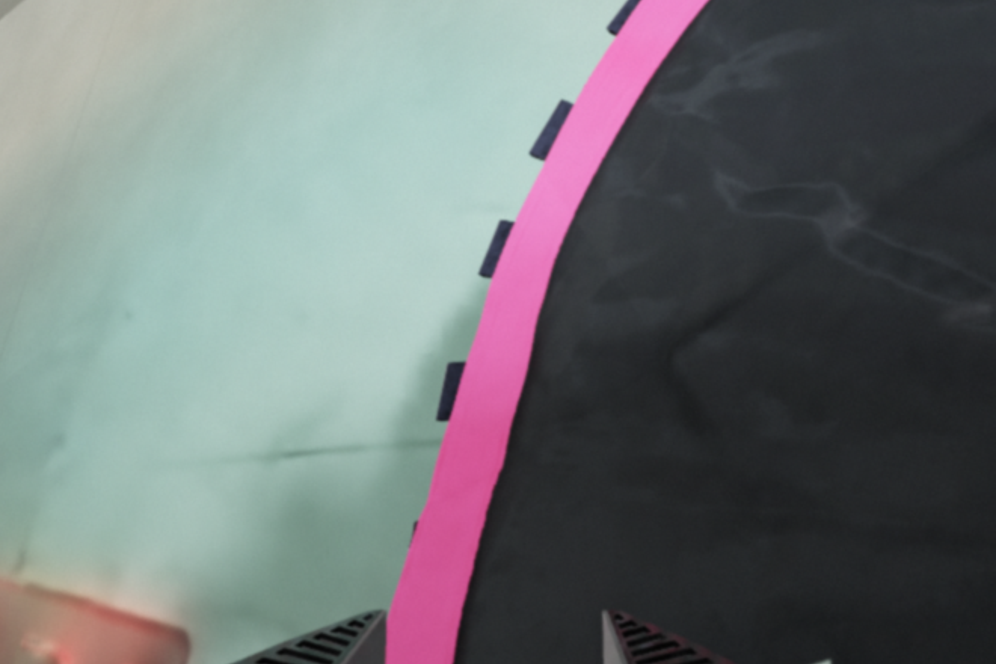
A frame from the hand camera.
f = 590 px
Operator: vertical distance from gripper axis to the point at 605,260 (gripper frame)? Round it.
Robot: 0.14 m up
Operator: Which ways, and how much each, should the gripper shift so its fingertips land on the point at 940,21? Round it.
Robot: 0.17 m right / 0.22 m up / 0.06 m forward
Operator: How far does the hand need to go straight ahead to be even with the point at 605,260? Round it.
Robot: 0.13 m
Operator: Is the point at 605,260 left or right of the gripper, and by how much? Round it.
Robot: 0.05 m right
